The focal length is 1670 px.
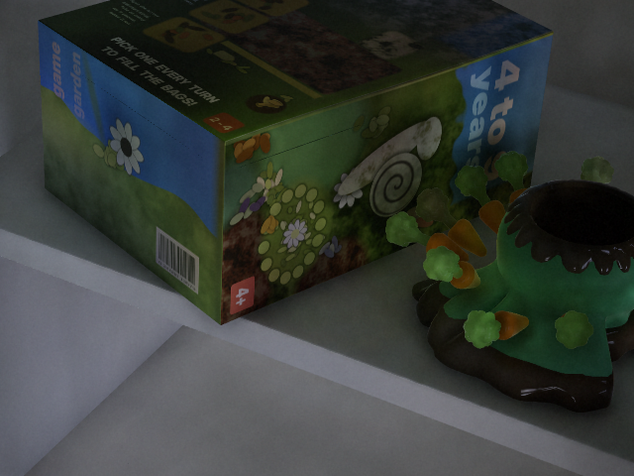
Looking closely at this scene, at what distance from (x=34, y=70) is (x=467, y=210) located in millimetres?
314

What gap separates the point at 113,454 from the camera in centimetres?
132.9

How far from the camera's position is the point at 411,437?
4.483ft

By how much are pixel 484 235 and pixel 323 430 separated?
1.081 feet

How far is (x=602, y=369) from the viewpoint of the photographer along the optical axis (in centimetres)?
94.8

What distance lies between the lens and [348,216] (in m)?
1.027

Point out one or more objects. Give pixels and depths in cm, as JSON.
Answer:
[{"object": "toy carrot", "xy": [475, 179], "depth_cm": 104.8}]

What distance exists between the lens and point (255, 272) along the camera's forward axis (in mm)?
995

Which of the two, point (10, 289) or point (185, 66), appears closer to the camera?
point (185, 66)

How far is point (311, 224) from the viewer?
1009 millimetres

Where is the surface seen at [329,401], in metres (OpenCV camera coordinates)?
(0.010, 0.137, 1.400)

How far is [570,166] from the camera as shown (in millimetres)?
1184

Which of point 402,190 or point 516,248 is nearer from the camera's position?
point 516,248

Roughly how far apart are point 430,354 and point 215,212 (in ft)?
0.500

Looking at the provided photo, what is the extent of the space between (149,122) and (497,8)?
0.859 ft

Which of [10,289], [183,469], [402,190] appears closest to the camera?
[402,190]

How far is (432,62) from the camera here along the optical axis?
40.52 inches

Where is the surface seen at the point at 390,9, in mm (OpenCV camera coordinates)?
(48, -149, 1091)
